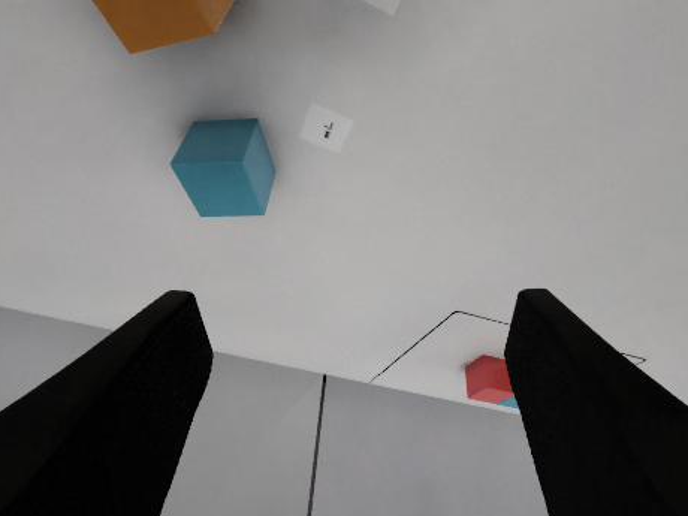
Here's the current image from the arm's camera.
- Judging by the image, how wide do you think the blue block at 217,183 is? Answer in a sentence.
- From the image, the width of the blue block at 217,183 is estimated at 6.0 cm.
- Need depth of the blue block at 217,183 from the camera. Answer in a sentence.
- The z-distance from the camera to the blue block at 217,183 is 22.7 cm.
